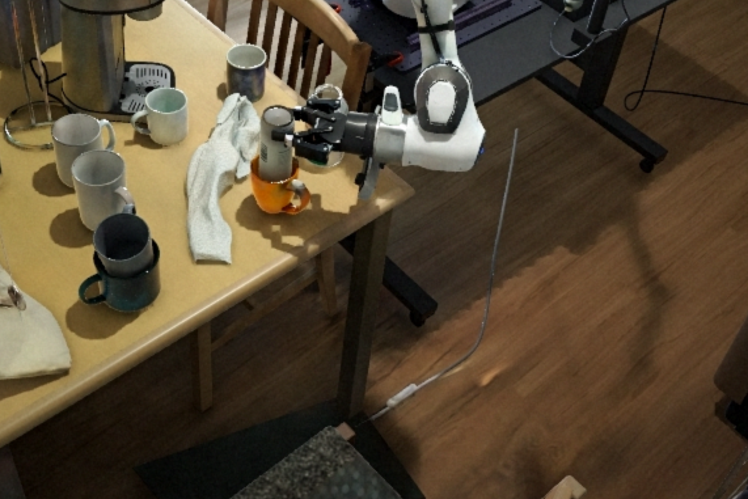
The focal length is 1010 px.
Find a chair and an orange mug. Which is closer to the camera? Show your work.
Chair: at (350, 46), depth ≈ 207.7 cm
Orange mug: at (262, 193), depth ≈ 179.8 cm
Depths: 179.8 < 207.7
Closer: orange mug
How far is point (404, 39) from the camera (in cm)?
223.4
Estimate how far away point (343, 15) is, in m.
2.279
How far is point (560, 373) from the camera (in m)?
2.625
